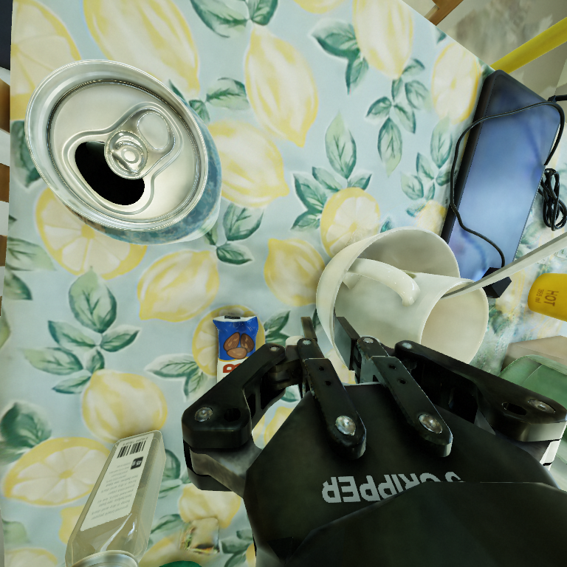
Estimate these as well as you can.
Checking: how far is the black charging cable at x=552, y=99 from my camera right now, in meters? about 0.280 m
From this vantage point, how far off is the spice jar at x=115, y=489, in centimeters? about 17.1 cm
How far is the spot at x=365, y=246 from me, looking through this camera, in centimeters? about 17.5 cm
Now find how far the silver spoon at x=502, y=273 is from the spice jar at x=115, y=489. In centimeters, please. about 32.6 cm
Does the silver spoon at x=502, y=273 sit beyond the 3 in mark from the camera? yes
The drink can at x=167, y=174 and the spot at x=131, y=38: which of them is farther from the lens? the spot at x=131, y=38
